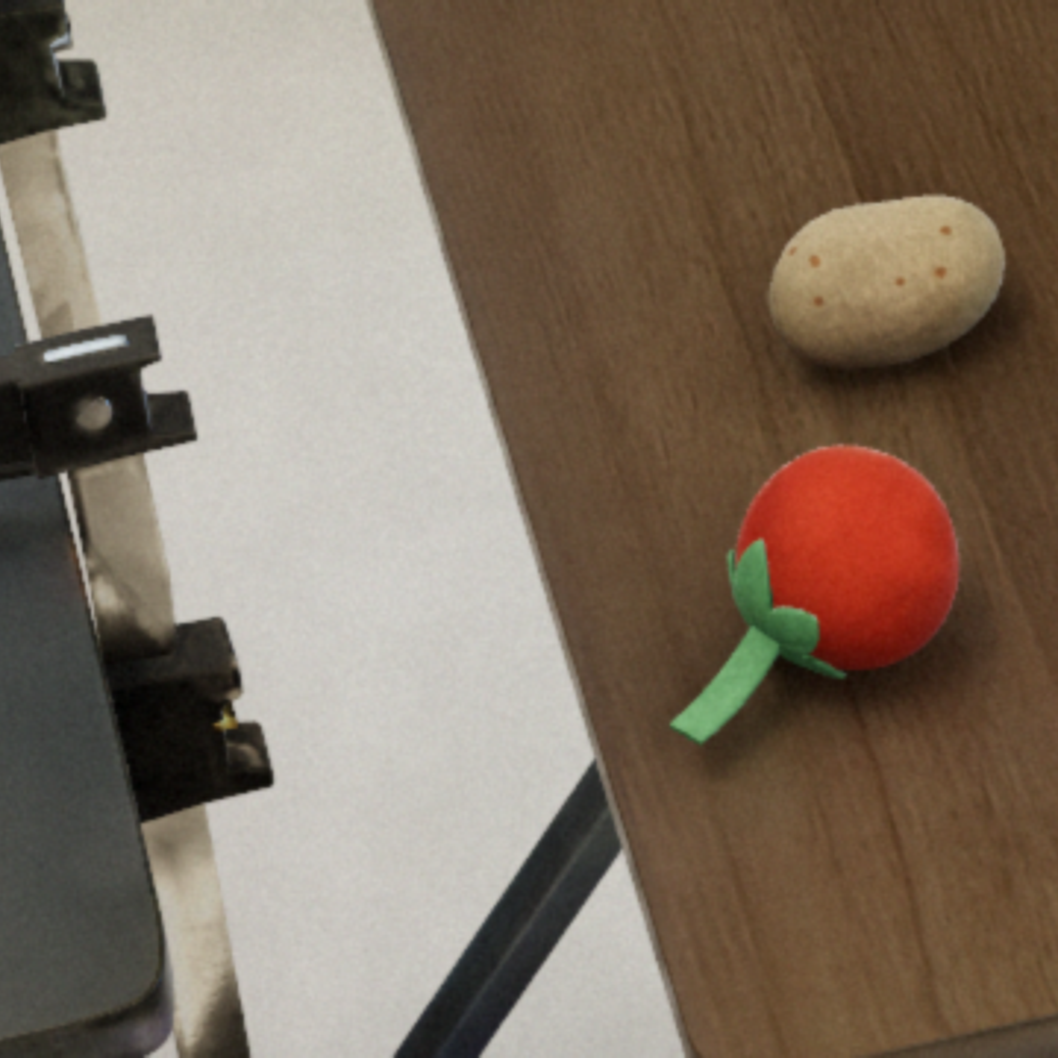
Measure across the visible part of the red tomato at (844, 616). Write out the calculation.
True size ≈ 4.8 cm
Opposite edges: (729, 577), (925, 644)
Size in the image = sqrt((925 - 729)^2 + (644 - 577)^2) = 207 px
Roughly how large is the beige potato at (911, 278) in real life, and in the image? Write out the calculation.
True size ≈ 5.9 cm
Opposite edges: (770, 302), (1004, 264)
Size in the image = sqrt((1004 - 770)^2 + (302 - 264)^2) = 237 px
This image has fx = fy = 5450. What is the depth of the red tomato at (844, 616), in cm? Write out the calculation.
Distance = focal length * true size / size in the image = 5450 * 4.8 / 207 = 126.4 cm
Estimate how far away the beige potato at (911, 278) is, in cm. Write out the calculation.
Distance = focal length * true size / size in the image = 5450 * 5.9 / 237 = 135.7 cm
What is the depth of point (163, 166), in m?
2.634
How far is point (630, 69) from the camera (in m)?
1.465
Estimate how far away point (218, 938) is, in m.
1.340
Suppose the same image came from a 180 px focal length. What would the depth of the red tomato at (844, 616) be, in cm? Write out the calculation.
Distance = focal length * true size / size in the image = 180 * 4.8 / 207 = 4.2 cm
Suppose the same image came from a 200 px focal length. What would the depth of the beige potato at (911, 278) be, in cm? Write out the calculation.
Distance = focal length * true size / size in the image = 200 * 5.9 / 237 = 5.0 cm
